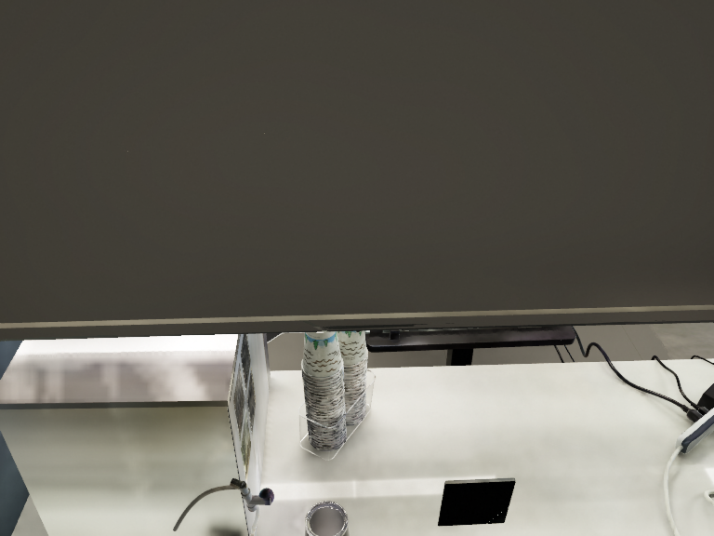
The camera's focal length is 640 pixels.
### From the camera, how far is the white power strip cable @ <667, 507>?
133.1 centimetres

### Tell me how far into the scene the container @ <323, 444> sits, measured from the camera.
143.0 centimetres

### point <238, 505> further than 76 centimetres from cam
Yep

